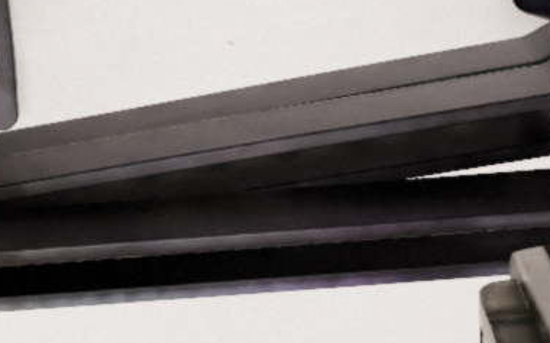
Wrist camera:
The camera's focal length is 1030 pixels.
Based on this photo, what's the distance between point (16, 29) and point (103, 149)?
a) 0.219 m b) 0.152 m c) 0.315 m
a
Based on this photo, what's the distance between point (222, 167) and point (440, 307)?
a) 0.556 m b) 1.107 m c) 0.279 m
c
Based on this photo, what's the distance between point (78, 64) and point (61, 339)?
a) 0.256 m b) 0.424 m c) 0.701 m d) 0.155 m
d
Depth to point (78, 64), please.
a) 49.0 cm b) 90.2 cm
a
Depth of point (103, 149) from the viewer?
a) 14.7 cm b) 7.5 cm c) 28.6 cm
c
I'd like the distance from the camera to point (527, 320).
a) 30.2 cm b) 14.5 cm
b
